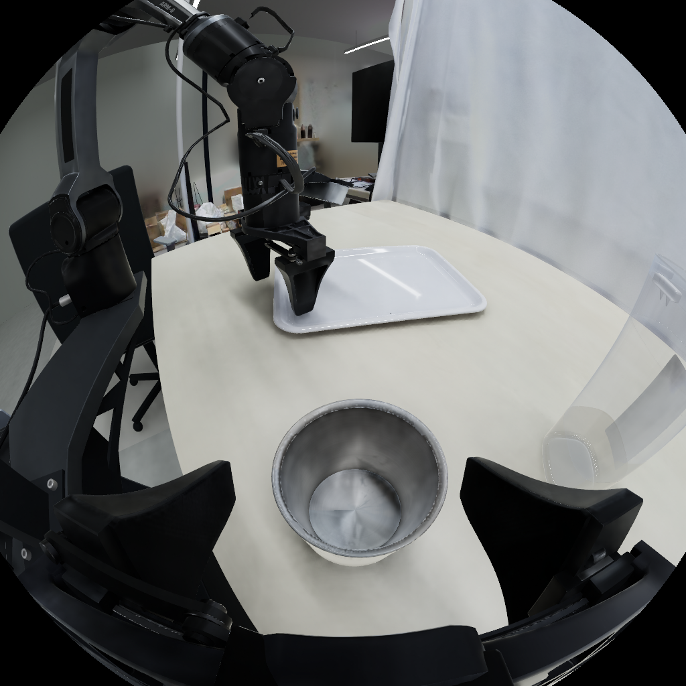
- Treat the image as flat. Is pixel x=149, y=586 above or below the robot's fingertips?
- below
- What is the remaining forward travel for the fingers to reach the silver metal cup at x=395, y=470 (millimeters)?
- 42 millimetres
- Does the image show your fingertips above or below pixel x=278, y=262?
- below
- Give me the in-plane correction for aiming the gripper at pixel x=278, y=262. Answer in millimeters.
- left by 59 millimetres, up by 117 millimetres
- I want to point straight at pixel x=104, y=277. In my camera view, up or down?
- up
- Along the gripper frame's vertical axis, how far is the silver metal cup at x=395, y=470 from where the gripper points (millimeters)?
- down by 19 millimetres
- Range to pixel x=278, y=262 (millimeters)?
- 232 millimetres
